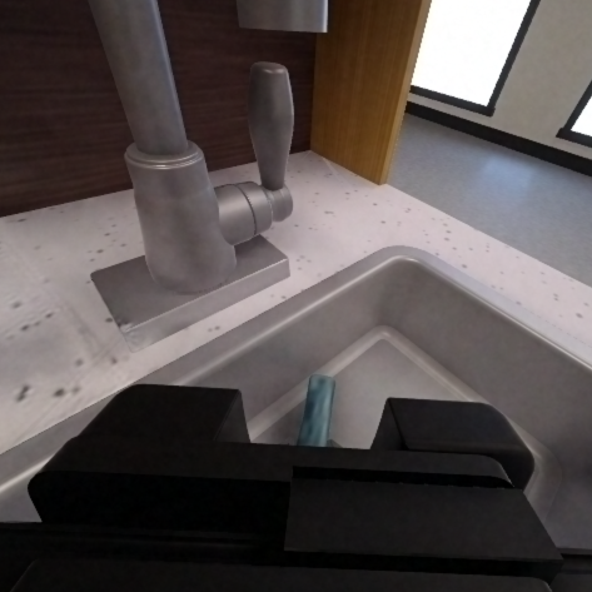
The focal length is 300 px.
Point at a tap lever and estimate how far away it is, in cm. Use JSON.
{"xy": [269, 130], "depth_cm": 13.7}
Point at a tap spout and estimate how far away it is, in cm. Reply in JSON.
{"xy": [132, 43], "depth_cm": 9.0}
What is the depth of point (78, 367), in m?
0.129
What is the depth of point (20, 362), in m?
0.128
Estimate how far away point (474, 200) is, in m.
1.701
